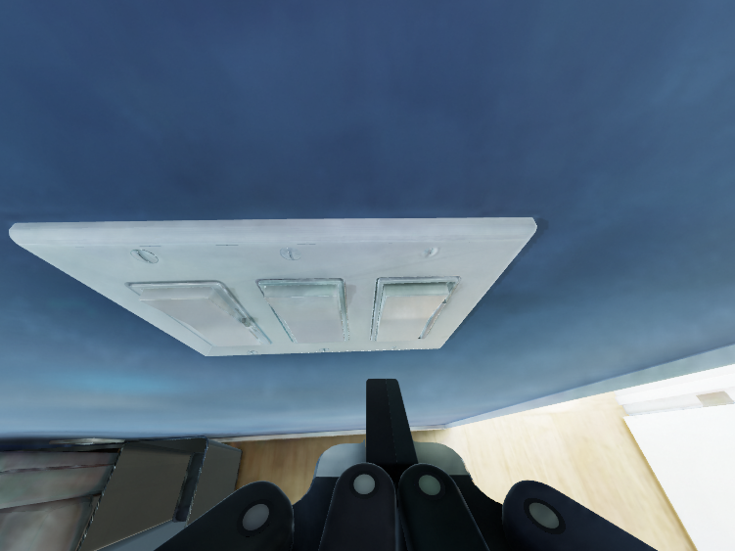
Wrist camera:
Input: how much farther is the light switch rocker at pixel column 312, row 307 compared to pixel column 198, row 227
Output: around 0.029 metres
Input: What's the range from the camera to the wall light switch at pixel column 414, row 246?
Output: around 0.079 metres
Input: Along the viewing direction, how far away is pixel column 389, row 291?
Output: around 0.094 metres
